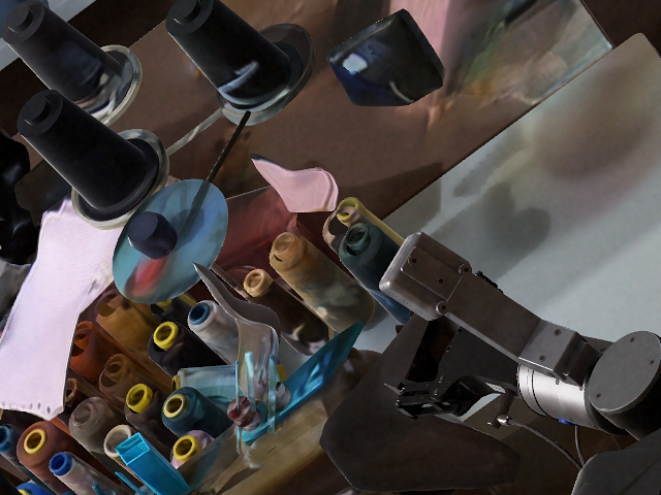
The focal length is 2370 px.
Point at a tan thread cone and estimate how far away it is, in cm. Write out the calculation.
Pixel: (311, 266)
Edge pixels: (303, 299), (337, 265)
Apparent size = sqrt((337 - 303)^2 + (299 - 265)^2) = 48 px
Physical size ≈ 4.3 cm
Distance = focal length * physical size / apparent size = 2370 * 4.3 / 48 = 212.3 cm
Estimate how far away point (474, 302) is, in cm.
150.3
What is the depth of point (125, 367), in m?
2.139
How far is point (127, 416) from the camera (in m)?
2.109
